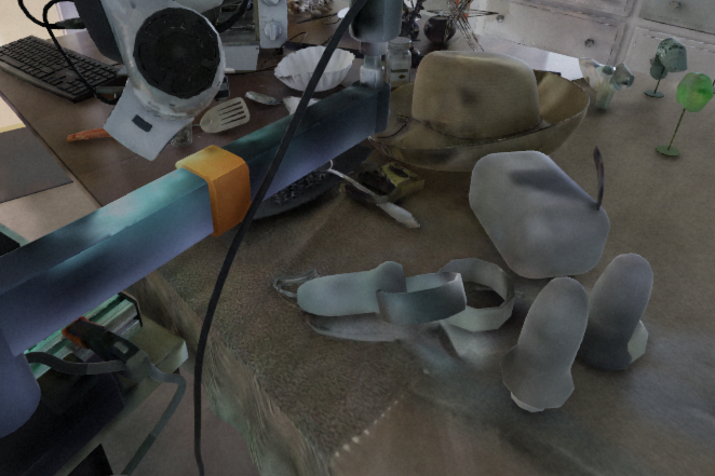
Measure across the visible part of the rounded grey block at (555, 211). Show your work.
Physical size ≈ 13.1 cm
Endpoints: (478, 219), (601, 207)
Size in pixels = √((601 − 478)² + (219 − 207)²) = 124 px
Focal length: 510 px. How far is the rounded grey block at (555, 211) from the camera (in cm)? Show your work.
Distance = focal length × physical size ÷ size in pixels = 510 × 13.1 ÷ 124 = 53.9 cm
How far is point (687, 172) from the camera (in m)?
0.727
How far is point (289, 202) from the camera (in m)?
0.673
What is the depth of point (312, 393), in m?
0.445
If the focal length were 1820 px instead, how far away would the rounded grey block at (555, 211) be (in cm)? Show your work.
Distance = focal length × physical size ÷ size in pixels = 1820 × 13.1 ÷ 124 = 192.3 cm
